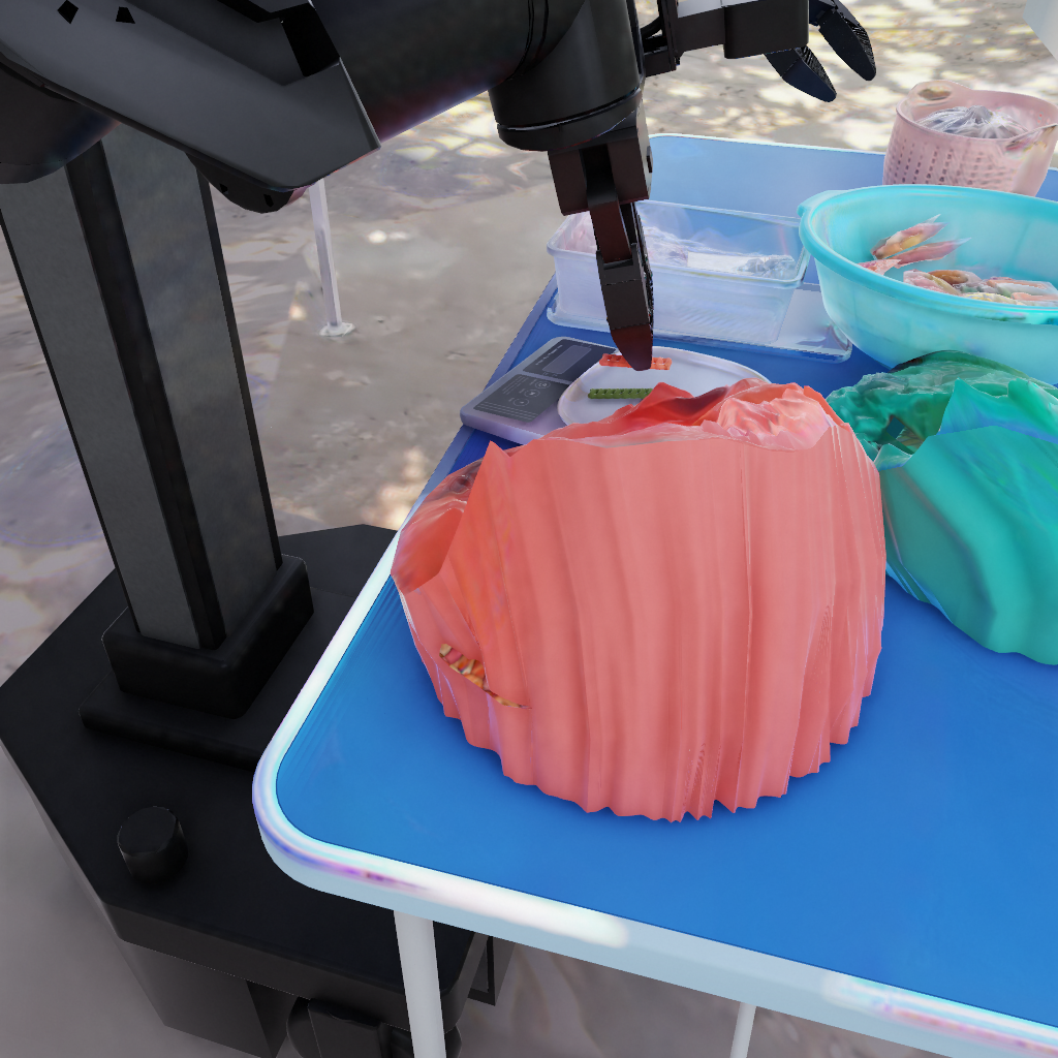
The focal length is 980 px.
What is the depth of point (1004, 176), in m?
1.039
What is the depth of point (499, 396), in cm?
80.3
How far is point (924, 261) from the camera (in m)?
0.984
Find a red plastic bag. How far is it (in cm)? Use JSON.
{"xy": [695, 537], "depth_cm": 43.3}
